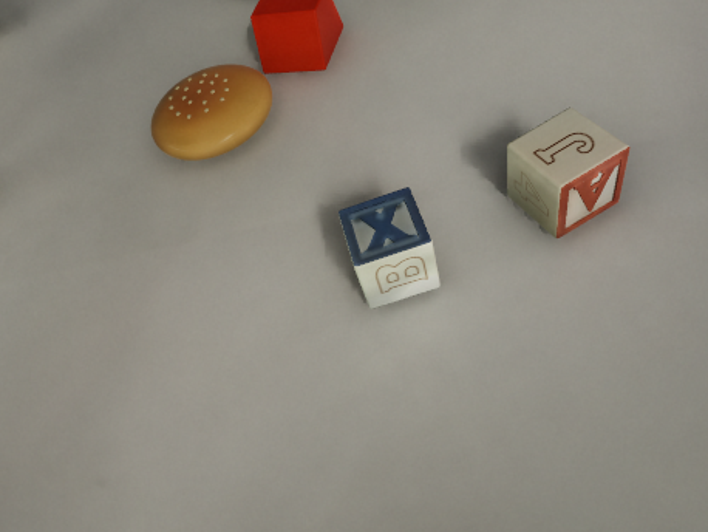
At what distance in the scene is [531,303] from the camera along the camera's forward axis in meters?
0.23

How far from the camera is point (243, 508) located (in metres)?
0.20

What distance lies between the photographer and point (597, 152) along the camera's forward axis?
0.22 meters

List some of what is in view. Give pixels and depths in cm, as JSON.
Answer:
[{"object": "alphabet block", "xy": [566, 178], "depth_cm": 21.7}, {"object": "red block", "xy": [285, 17], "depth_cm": 32.7}]

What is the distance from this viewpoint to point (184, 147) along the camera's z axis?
311 millimetres

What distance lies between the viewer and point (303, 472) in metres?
0.20

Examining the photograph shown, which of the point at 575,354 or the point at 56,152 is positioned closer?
the point at 575,354

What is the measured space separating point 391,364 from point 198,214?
133 mm

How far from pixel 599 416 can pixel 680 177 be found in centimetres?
10.8

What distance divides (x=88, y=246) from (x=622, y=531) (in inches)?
10.34

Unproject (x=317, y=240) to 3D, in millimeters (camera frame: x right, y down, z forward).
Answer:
(-17, -11, 267)

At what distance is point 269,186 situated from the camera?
0.969 feet

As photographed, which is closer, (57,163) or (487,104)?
(487,104)

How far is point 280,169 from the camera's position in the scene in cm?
30.1

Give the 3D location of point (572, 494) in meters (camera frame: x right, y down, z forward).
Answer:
(0.066, 0.069, 0.184)

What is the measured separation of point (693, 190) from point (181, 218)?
0.736 ft

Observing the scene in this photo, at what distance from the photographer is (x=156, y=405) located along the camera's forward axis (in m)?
0.23

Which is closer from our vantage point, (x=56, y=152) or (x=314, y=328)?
(x=314, y=328)
